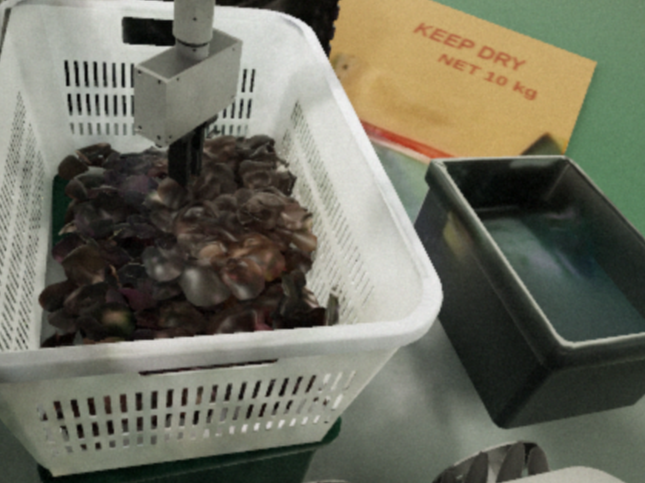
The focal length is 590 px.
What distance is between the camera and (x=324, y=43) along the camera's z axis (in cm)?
158.4

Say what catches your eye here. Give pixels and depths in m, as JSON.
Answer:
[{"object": "white basket", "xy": [28, 40], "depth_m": 0.820}]

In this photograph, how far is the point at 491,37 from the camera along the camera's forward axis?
2.374m

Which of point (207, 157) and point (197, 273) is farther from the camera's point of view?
point (207, 157)

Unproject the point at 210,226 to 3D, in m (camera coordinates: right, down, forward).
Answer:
(-0.146, -0.019, 0.764)

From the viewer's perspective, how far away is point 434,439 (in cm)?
103.9

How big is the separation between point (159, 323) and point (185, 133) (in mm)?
225

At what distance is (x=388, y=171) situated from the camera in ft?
5.256

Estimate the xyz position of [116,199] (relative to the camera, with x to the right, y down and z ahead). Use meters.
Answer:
(-0.289, -0.059, 0.824)

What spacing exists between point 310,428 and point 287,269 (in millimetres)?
239

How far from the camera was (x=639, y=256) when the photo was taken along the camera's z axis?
1160 millimetres

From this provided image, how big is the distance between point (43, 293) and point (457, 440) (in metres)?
0.727

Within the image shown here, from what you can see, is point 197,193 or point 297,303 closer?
point 297,303

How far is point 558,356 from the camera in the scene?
91.1 centimetres

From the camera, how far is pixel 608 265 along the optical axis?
1.222 meters

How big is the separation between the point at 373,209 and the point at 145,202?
33.3 centimetres

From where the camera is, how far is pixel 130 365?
0.433m

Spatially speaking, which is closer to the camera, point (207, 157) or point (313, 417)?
point (313, 417)
